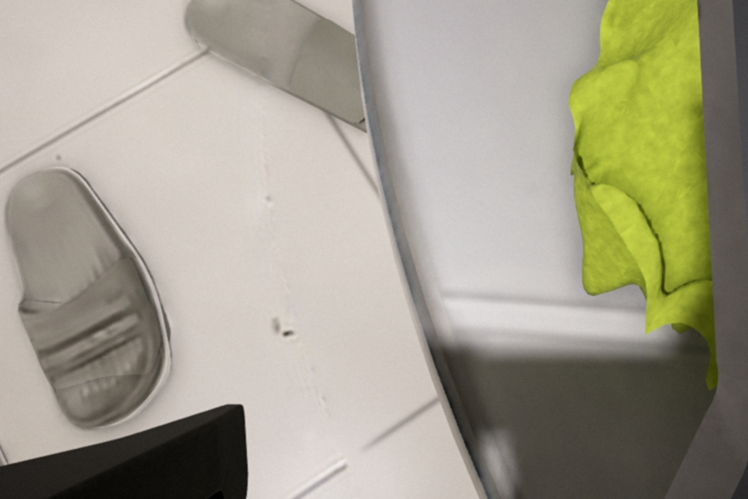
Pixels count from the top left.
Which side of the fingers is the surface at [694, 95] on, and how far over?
The TCP must translate sideways to align with the surface at [694, 95], by 4.0 cm right.
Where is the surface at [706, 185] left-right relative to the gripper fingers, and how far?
The arm's lateral step to align the jaws with the surface at [706, 185] is 4.3 cm right.
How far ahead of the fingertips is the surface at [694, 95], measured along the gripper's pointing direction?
Measured along the approach axis, the fingertips are short of the surface at [694, 95] by 9.1 cm.
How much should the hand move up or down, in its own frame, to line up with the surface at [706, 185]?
The gripper's vertical error to the surface at [706, 185], expressed in its own frame, is 1.8 cm up.
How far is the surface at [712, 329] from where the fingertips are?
From the fingertips, the distance to the surface at [712, 329] comes to 7.7 cm.
